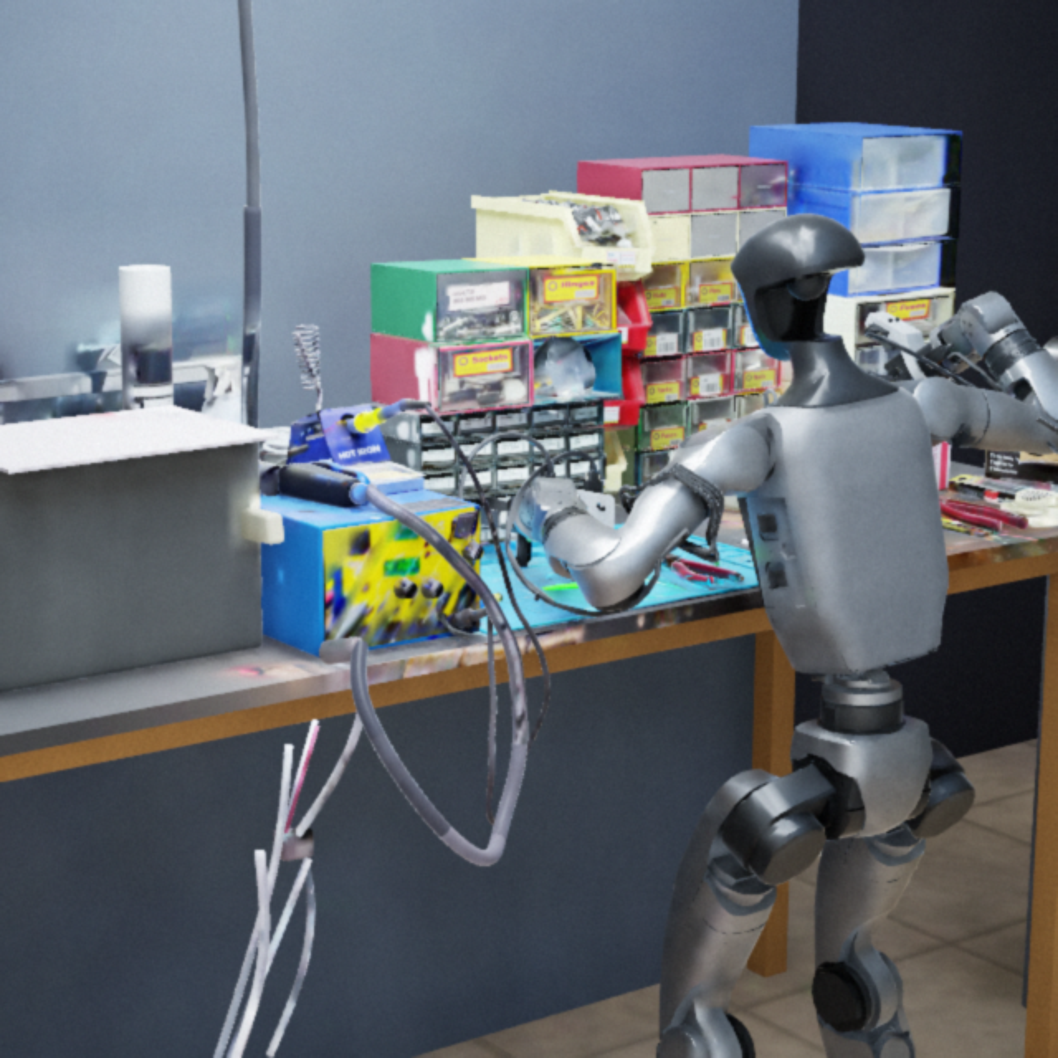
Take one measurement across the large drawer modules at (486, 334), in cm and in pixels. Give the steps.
Physical span ~ 29.7 cm
Endpoints: (370, 340), (619, 329)
Span in the image = sqrt((619 - 370)**2 + (340 - 329)**2) = 249 px
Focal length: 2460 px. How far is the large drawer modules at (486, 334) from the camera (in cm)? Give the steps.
Distance from the camera = focal length * physical span / span in the image = 2460 * 29.7 / 249 = 293.4 cm
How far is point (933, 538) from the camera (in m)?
2.63
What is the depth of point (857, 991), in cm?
287.1
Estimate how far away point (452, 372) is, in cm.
281.1
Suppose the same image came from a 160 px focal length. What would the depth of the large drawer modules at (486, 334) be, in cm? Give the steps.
Distance from the camera = focal length * physical span / span in the image = 160 * 29.7 / 249 = 19.1 cm
